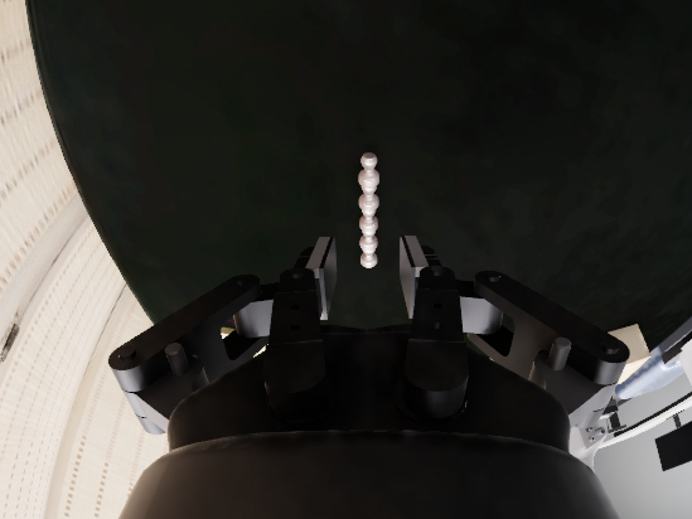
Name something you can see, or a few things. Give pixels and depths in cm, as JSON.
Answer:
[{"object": "beaded rod", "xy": [366, 176], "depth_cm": 16.4}]

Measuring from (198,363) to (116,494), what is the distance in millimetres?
898

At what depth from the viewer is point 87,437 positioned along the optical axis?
58.8 cm

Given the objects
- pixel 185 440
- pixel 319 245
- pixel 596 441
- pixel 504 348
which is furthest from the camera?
pixel 596 441

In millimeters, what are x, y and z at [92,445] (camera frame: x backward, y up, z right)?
(-589, -462, -613)

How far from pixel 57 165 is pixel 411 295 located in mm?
448

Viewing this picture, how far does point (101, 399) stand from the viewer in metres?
0.661

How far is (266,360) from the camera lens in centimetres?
6.5

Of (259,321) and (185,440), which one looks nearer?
(185,440)

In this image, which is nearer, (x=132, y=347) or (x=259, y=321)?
(x=132, y=347)

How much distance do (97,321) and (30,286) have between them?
1.481ft

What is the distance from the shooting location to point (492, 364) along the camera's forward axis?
0.071 m

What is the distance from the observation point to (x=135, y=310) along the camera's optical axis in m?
0.837

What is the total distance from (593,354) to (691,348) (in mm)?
604

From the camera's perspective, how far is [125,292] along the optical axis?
2.721 feet

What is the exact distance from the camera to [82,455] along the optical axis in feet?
1.826

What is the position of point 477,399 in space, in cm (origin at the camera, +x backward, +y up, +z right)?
(-6.1, -2.9, 2.5)

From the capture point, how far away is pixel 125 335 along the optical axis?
785mm
